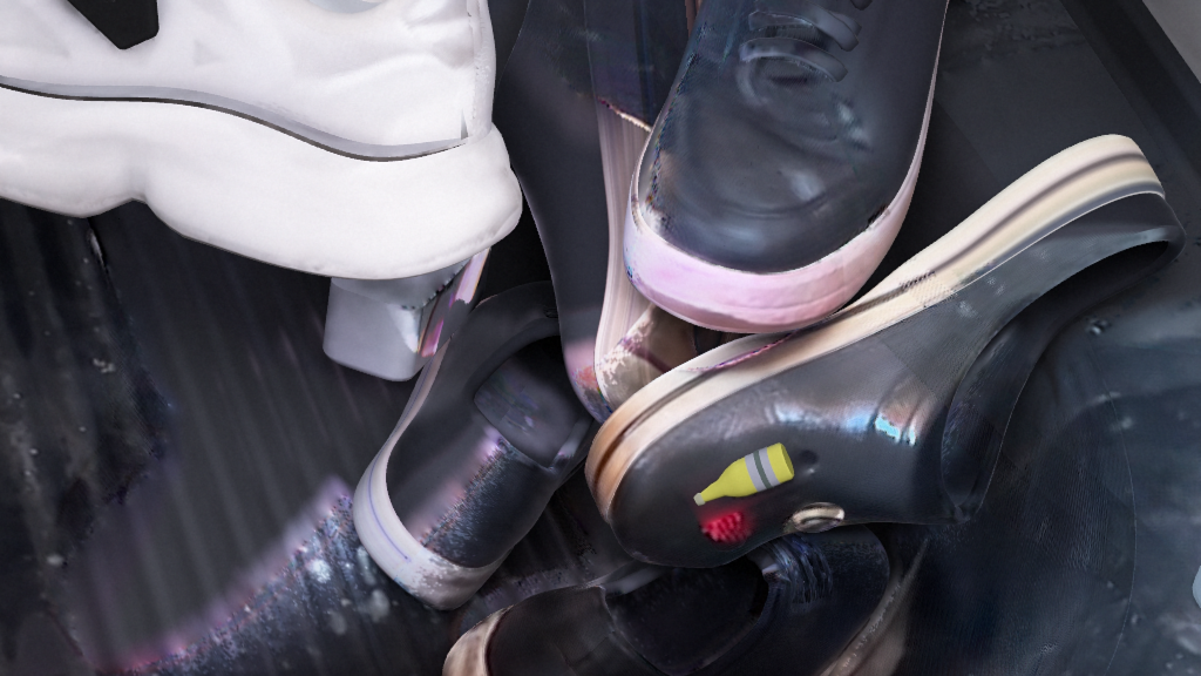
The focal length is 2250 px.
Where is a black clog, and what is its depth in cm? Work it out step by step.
Position in the image: (779, 410)
Endpoints: (627, 552), (1186, 239)
Size in the image = √((1186 - 627)² + (552 - 239)²) = 641 px
True size ≈ 22.8 cm
Depth = focal length × true size / size in the image = 2250 × 22.8 / 641 = 80.0 cm
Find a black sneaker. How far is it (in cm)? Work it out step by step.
Position in the image: (744, 208)
Endpoints: (648, 134), (917, 179)
Size in the image = √((917 - 648)² + (179 - 134)²) = 273 px
True size ≈ 10.0 cm
Depth = focal length × true size / size in the image = 2250 × 10.0 / 273 = 82.4 cm
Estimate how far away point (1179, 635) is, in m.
0.744
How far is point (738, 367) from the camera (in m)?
0.806
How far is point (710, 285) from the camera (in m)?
0.779
